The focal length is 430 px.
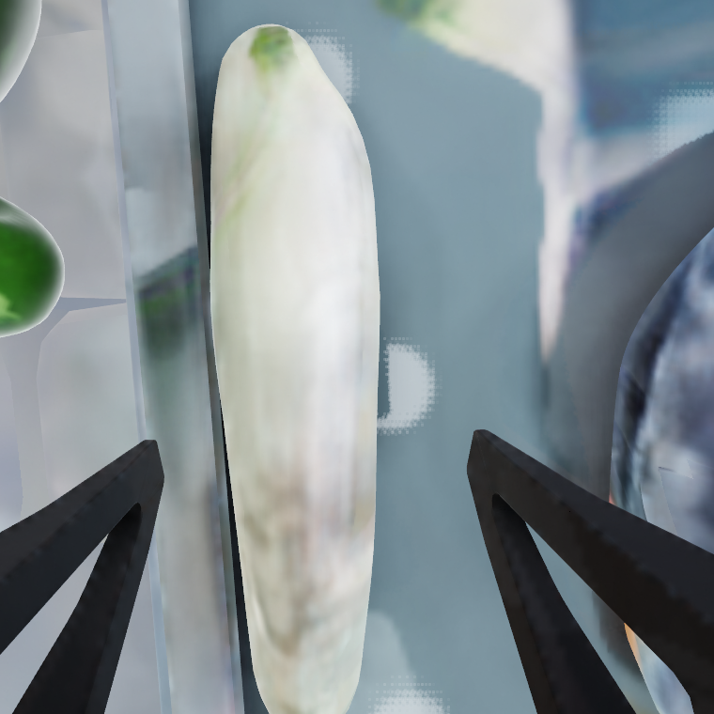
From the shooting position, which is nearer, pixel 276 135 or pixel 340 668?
pixel 276 135

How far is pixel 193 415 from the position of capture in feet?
0.548

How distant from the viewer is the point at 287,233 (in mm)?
133

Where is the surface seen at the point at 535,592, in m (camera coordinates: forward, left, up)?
(0.094, -0.034, -0.045)

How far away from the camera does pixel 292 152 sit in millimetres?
129

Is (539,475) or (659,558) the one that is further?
(539,475)

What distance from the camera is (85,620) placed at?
0.084 metres

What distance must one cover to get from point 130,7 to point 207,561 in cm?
21.7

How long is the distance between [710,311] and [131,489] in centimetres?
16.5

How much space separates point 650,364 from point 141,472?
0.157 m

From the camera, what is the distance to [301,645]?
5.77 inches

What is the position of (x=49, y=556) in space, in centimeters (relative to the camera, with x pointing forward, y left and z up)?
(6.4, 4.8, -3.0)

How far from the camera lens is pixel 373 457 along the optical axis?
5.88 inches

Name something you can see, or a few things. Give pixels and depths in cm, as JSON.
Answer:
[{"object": "white radish", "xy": [267, 239], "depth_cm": 13.5}]

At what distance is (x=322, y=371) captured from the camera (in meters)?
0.136

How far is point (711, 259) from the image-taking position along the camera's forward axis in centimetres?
14.6

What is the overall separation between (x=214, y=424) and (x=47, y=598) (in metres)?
0.108

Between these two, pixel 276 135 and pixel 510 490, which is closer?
pixel 510 490
